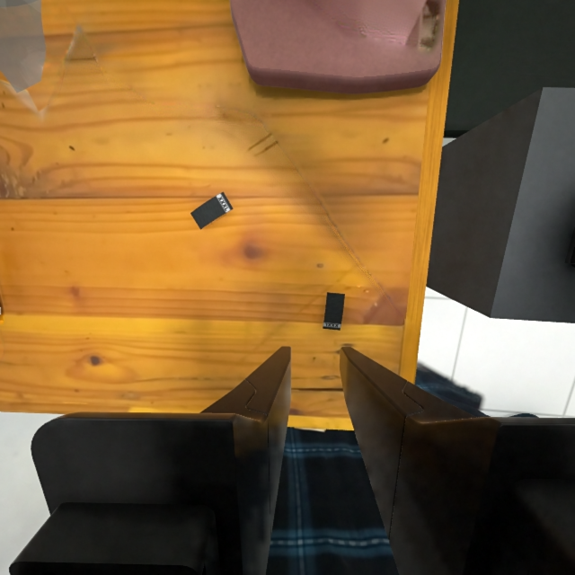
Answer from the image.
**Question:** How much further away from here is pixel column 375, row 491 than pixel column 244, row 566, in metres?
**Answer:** The additional distance from the camera to pixel column 375, row 491, beyond pixel column 244, row 566, is 0.029m.

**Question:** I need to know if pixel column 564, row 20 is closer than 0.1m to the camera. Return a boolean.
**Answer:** False

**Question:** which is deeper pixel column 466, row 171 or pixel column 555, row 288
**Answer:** Measured from the camera, the farther of pixel column 466, row 171 and pixel column 555, row 288 is pixel column 466, row 171.

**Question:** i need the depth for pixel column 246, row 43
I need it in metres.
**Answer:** The depth at pixel column 246, row 43 is 0.135m.

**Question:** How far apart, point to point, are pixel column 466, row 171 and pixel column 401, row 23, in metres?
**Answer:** Measured in 3D, the distance from pixel column 466, row 171 to pixel column 401, row 23 is 0.131m.

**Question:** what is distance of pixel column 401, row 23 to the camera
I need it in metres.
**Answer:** The image puts pixel column 401, row 23 at a depth of 0.133m.

